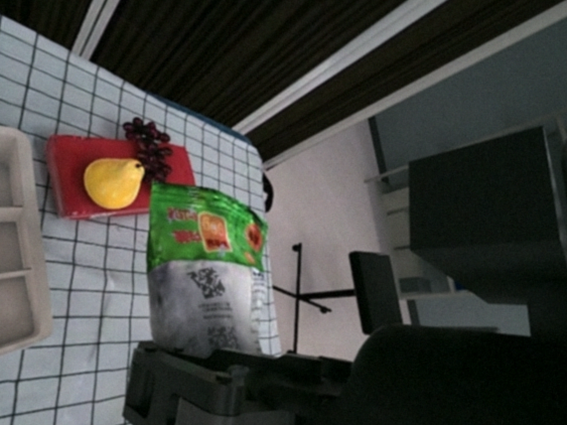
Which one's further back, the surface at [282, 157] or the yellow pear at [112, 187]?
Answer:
the surface at [282, 157]
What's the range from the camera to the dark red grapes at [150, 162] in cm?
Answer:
roughly 45 cm
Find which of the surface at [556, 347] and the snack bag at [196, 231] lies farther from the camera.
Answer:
the snack bag at [196, 231]
